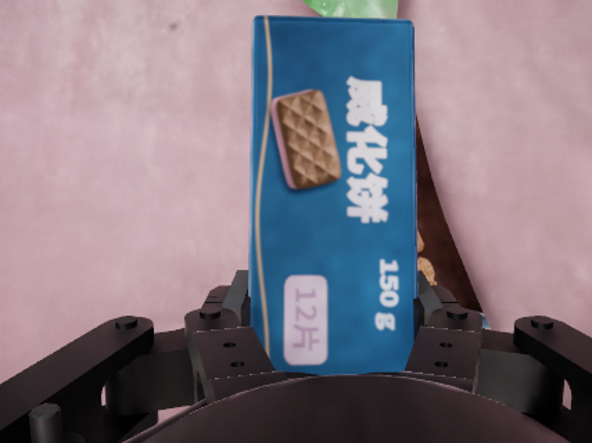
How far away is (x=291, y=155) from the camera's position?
17.6 cm

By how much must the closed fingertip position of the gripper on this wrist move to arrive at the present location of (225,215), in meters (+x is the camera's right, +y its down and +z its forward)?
(-0.058, -0.030, 0.261)

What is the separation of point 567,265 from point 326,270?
0.328 m

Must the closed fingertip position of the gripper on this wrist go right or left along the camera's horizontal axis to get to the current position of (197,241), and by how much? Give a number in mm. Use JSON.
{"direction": "left", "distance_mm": 77}

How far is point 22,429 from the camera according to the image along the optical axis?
0.372ft

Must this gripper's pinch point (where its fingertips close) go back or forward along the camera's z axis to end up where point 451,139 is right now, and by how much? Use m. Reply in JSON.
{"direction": "forward", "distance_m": 0.262}

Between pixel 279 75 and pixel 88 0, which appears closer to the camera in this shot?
pixel 279 75

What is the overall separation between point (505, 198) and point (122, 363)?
1.195ft

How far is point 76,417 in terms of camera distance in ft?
0.418

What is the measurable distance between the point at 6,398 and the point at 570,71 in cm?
44.1

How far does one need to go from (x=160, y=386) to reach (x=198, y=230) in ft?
1.020

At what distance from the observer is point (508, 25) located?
0.466 m

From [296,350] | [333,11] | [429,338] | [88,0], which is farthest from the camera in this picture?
[88,0]

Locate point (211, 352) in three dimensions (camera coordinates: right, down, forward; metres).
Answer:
(-0.016, 0.024, 0.125)

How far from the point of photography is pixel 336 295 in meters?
0.172

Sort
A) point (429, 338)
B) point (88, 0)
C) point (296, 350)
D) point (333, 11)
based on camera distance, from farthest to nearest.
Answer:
1. point (88, 0)
2. point (333, 11)
3. point (296, 350)
4. point (429, 338)

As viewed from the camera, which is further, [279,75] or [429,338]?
[279,75]

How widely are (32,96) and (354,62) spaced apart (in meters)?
0.357

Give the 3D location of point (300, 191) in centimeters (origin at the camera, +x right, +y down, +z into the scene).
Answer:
(0.1, -0.8, 17.5)

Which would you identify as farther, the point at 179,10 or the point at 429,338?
the point at 179,10

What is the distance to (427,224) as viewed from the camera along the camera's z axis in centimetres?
43.0

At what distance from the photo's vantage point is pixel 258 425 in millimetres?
62

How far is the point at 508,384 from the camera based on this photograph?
0.490 ft

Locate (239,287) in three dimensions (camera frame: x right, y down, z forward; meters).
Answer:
(-0.015, 0.018, 0.182)

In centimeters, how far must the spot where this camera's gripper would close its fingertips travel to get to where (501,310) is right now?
28.3

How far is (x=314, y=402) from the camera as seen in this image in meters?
0.064

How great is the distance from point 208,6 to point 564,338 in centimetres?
39.4
